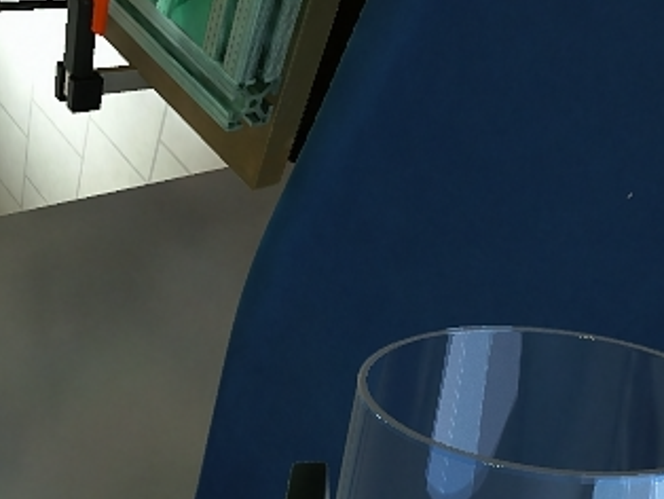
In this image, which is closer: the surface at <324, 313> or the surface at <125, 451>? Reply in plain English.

The surface at <324, 313> is closest.

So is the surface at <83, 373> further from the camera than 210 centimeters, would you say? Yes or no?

no

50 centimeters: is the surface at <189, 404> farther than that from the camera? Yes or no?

yes

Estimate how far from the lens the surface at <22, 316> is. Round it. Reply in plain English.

101 centimeters from the camera.

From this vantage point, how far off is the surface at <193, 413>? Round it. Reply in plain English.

Close to 99 centimeters.

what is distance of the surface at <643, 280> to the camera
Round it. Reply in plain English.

I'd say 27 centimeters.

